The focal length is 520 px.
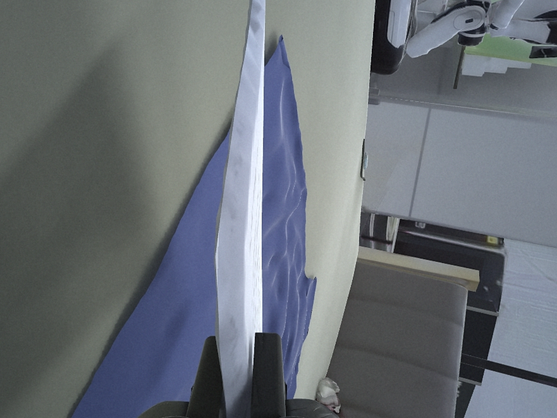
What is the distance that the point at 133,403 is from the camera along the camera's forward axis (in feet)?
1.072

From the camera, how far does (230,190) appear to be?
0.096 metres

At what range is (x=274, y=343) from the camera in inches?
4.95

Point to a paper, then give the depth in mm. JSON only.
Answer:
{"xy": [233, 250], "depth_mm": 91}

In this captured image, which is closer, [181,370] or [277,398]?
[277,398]

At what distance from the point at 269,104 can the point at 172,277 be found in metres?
0.198

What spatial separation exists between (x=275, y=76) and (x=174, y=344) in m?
0.253

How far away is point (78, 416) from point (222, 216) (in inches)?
9.26

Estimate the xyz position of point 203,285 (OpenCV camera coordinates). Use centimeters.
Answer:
(-5.9, 6.0, 40.3)

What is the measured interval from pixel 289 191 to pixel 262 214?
0.091 metres

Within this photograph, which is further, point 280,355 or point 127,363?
point 127,363

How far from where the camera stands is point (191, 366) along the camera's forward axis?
1.320 feet

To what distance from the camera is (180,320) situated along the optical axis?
376mm

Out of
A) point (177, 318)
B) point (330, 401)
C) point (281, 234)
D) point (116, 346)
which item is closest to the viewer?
point (116, 346)

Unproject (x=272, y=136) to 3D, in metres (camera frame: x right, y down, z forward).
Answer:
(-0.006, -0.068, 0.484)

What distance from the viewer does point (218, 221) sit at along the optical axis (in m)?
0.091

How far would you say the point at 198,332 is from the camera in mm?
403

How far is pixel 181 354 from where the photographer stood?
1.237 ft
